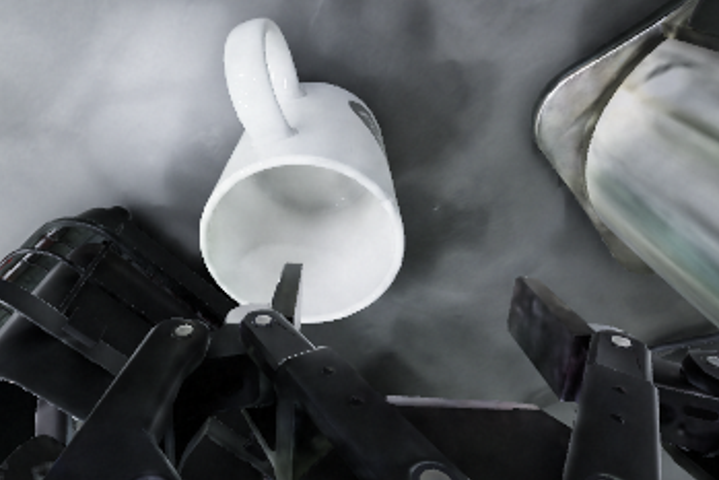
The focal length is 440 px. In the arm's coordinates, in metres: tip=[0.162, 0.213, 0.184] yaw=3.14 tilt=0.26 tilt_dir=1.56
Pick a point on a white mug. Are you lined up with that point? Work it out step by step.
White mug: pixel (347, 227)
Going straight down, the gripper lands at: (376, 154)
Gap right in the image ~ -0.015 m
Gap up in the image ~ -0.036 m
Image right, in the arm's axes = (cos(yaw), sin(yaw)) = (cos(3.14), sin(3.14)) = (-1.000, 0.002)
Image up, in the arm's axes = (-sin(yaw), cos(yaw)) = (-0.002, -1.000)
Move = gap right * image right + gap up * image up = -0.015 * (-1.000, 0.002) + (-0.036) * (-0.002, -1.000) = (0.015, 0.036) m
Goal = tip + move = (0.162, 0.213) + (0.015, 0.036) = (0.177, 0.249) m
Length of the move = sqrt(0.015**2 + 0.036**2) = 0.039 m
Lined up (within 0.02 m)? 0.039 >= 0.02, so no
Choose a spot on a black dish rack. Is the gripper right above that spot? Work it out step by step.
Black dish rack: pixel (54, 324)
Going straight down, the gripper lands at: (376, 154)
Gap right in the image ~ -0.143 m
Gap up in the image ~ -0.038 m
Image right, in the arm's axes = (cos(yaw), sin(yaw)) = (cos(3.14), sin(3.14)) = (-1.000, 0.002)
Image up, in the arm's axes = (-sin(yaw), cos(yaw)) = (-0.002, -1.000)
Move = gap right * image right + gap up * image up = -0.143 * (-1.000, 0.002) + (-0.038) * (-0.002, -1.000) = (0.143, 0.038) m
Goal = tip + move = (0.162, 0.213) + (0.143, 0.038) = (0.305, 0.251) m
Length of the move = sqrt(0.143**2 + 0.038**2) = 0.148 m
Lined up (within 0.02 m)? 0.148 >= 0.02, so no
